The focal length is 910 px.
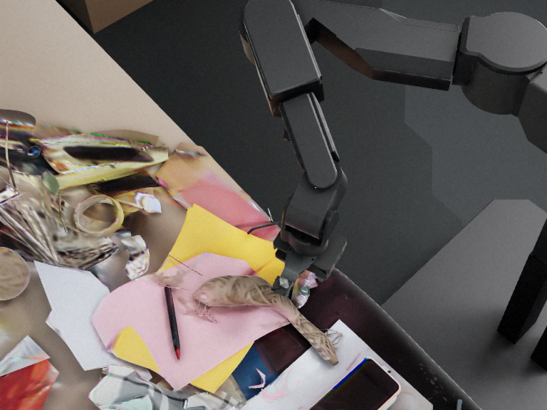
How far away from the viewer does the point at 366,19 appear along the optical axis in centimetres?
138.5

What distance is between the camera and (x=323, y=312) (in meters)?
1.51

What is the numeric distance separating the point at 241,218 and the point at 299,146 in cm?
34.3

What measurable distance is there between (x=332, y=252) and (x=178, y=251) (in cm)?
30.2

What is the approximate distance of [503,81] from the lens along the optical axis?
1335 mm

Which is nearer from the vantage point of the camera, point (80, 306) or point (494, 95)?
point (494, 95)

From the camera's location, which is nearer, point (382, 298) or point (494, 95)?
point (494, 95)

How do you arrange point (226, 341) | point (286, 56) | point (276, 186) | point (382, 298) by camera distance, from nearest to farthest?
1. point (286, 56)
2. point (226, 341)
3. point (382, 298)
4. point (276, 186)

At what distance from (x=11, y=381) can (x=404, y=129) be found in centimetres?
156.6

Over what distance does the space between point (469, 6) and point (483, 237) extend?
107.4cm

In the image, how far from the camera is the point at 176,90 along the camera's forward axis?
2.82m

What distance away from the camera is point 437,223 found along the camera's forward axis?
8.321 feet

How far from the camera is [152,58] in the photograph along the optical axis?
2.89 metres

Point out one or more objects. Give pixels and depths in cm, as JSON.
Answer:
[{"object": "orange-pink flat sheet", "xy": [193, 174], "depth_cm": 171.8}, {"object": "yellow sheet", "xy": [124, 344], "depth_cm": 149.3}]

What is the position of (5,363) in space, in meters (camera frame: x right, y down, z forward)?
(-0.447, 0.264, 1.517)

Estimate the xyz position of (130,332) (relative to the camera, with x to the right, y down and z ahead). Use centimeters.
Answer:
(-23.6, 21.1, 150.6)

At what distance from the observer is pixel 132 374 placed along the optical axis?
143.2 cm

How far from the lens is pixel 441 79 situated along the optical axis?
137.2 cm
